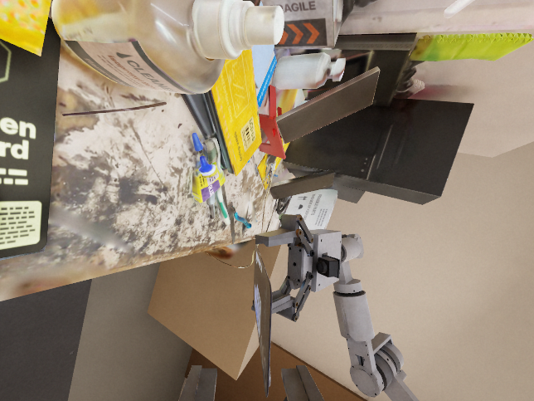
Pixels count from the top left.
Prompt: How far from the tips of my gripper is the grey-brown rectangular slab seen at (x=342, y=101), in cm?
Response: It measures 38.3 centimeters.

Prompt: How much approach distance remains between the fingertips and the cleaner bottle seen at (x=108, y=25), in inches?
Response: About 0.3 inches.

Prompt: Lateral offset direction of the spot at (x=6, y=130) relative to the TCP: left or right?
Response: The answer is left.

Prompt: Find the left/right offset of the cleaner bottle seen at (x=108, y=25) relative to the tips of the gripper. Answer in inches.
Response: Just about 2.7 inches to the left.

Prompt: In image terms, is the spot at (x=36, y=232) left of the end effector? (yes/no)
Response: yes

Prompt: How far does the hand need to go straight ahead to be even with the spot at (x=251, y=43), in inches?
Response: 0.3 inches or so.

